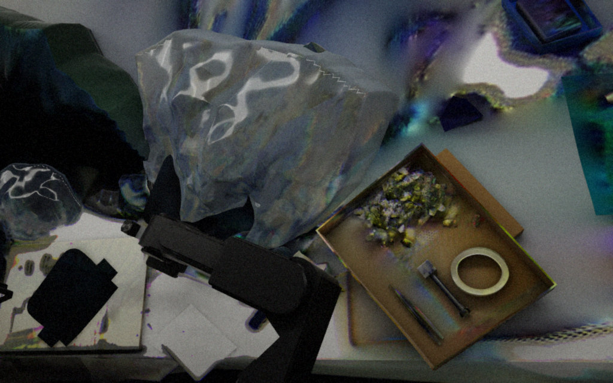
> Please tell me the depth of the small crumpled clear bag at pixel x=29, y=215 as seen from the camera. [metres] No need to be exact.
1.4 m
> the depth at the spot at pixel x=87, y=139, in metres? No need to be exact.
1.4 m
> what is distance of the dark blue offcut at pixel x=453, y=113 to the camera
[metres] No need to be exact.
1.3 m
> Tell me which of the white square sheet at pixel x=197, y=334 and the spot at pixel x=76, y=29 is more distant from the lens.
the spot at pixel x=76, y=29
> Depth to the spot at pixel x=142, y=139, please. [metres] No need to be exact.
1.4 m
> Need depth of the spot at pixel x=516, y=239 from the camera. [metres] No need to be exact.
1.2 m
> Which is the more distant of the spot at pixel x=463, y=233 and the spot at pixel x=85, y=34?
the spot at pixel x=85, y=34
> Camera distance of the spot at pixel x=179, y=225, in metres? No need to be exact.
1.1 m
